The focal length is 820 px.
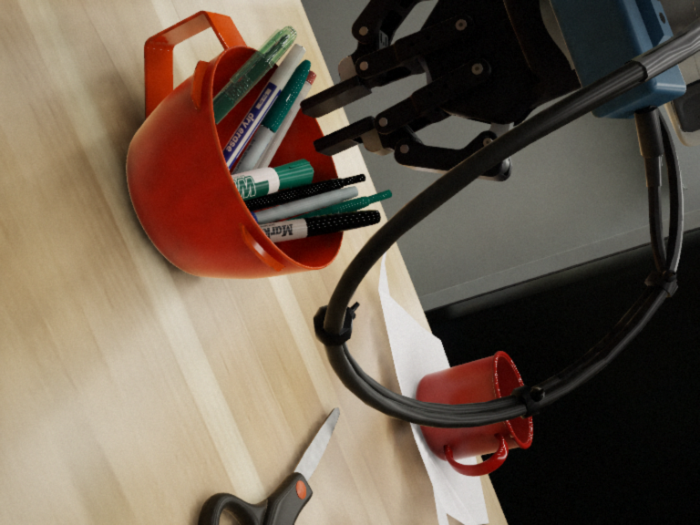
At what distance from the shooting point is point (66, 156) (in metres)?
0.43

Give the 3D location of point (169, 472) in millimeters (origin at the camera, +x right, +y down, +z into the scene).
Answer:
(-94, 110, 426)

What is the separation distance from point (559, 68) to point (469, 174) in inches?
8.98

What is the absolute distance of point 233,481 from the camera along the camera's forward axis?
47.1 cm

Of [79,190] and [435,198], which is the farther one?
[79,190]

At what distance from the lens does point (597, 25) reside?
31.3 centimetres

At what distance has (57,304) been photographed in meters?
0.39

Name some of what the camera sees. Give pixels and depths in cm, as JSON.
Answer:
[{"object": "black pen", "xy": [313, 189], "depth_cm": 51.4}, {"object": "white paper", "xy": [416, 348], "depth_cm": 77.2}, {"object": "black scissors", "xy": [296, 495], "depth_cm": 50.1}, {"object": "grey marker", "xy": [281, 214], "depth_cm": 50.2}]

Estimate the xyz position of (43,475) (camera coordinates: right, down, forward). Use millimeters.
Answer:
(-133, 93, 355)

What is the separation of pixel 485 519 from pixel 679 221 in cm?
53.3

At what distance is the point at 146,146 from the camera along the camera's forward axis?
0.45 metres

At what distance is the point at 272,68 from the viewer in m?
0.51

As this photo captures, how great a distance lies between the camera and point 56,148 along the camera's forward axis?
1.398ft

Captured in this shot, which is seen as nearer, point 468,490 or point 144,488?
point 144,488

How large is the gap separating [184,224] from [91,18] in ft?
0.49

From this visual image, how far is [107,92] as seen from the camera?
479 millimetres

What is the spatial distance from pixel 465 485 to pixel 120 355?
1.493 ft

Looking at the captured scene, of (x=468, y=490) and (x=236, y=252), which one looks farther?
(x=468, y=490)
